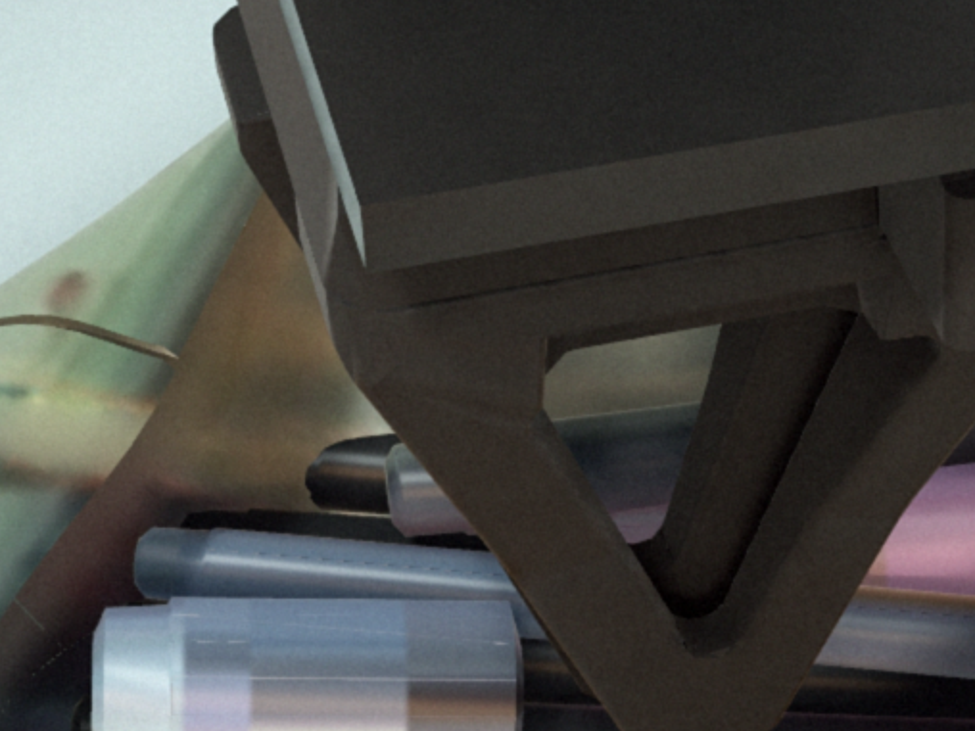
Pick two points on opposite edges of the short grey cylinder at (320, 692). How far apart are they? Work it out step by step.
True size ≈ 4.4 cm
Opposite edges: (92, 692), (523, 692)
Size in the image = 523 − 92 = 431 px
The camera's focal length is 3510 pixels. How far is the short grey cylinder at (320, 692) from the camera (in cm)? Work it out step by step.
Depth = focal length × true size / size in the image = 3510 × 4.4 / 431 = 35.8 cm
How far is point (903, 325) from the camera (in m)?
0.295
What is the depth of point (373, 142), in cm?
24.9
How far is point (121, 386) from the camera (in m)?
0.352
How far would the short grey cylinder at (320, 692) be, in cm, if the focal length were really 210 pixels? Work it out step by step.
Depth = focal length × true size / size in the image = 210 × 4.4 / 431 = 2.1 cm
